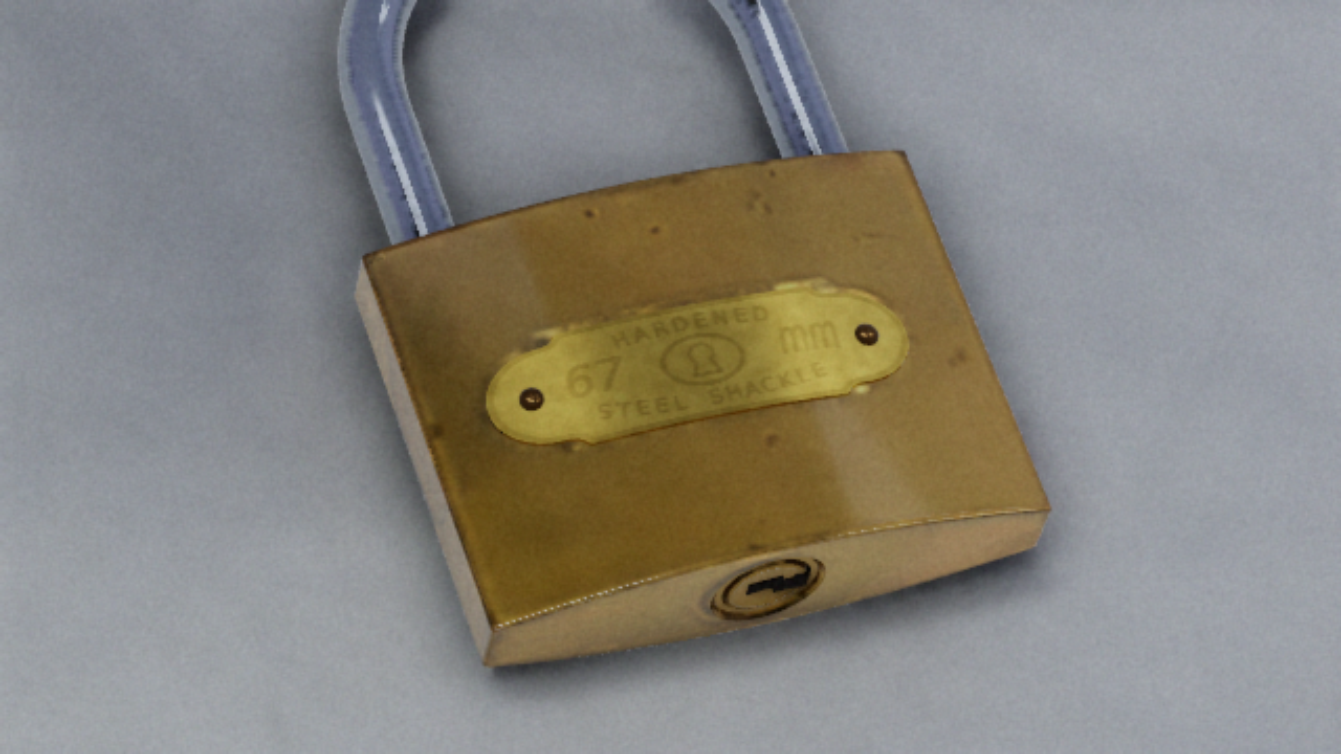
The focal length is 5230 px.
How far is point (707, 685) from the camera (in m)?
0.587
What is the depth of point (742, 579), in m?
0.580
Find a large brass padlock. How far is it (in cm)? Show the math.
Location: (635, 413)
Edge pixels: (383, 380), (921, 194)
Apparent size = sqrt((921 - 383)^2 + (380 - 194)^2) = 569 px
True size ≈ 6.8 cm
Distance from the camera = focal length * true size / apparent size = 5230 * 6.8 / 569 = 62.5 cm
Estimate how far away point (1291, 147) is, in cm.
64.2
